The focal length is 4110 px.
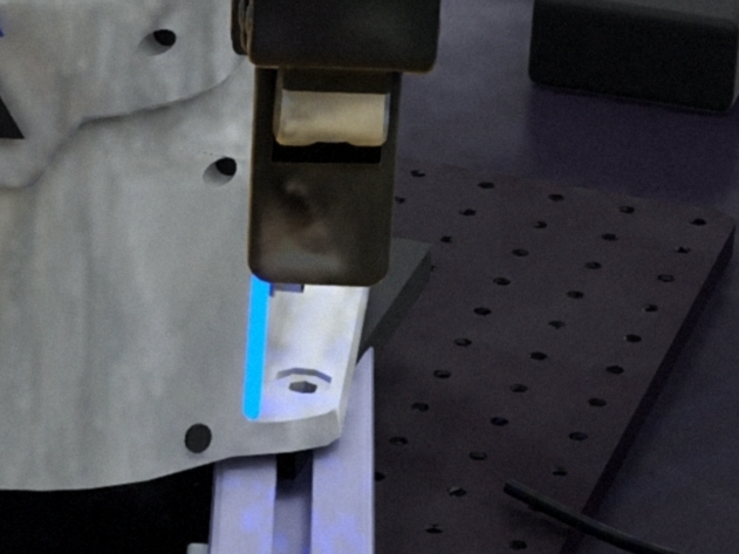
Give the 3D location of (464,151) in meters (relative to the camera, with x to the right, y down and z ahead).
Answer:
(0.035, -0.046, 1.512)

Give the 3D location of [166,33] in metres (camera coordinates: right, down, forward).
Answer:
(-0.054, -0.065, 1.092)

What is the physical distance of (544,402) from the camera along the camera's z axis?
1.297 metres

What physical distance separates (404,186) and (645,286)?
0.108 meters

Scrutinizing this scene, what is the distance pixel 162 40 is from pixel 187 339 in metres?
0.085

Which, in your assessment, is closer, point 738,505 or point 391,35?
point 391,35

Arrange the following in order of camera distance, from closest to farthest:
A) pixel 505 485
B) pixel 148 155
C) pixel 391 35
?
pixel 391 35 < pixel 148 155 < pixel 505 485

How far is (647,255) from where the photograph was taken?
1.404 meters

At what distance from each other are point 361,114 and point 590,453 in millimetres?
669

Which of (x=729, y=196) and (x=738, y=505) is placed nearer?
(x=738, y=505)

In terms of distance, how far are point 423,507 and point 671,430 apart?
12.1 centimetres

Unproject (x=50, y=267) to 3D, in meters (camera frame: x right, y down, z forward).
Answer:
(-0.085, -0.003, 1.101)

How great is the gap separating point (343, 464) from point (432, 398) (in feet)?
0.478

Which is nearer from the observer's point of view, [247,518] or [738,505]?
[247,518]

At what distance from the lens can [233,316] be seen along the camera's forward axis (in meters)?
1.128

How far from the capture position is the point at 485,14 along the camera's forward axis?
1640 mm

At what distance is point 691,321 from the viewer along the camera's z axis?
1376mm

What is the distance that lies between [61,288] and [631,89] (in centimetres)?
49.7

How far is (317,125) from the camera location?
23.87 inches

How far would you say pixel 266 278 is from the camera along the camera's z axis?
62.9 centimetres

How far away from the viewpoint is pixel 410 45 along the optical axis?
1.922 ft

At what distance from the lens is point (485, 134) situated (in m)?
1.528

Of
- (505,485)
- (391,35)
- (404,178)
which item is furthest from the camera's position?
(404,178)
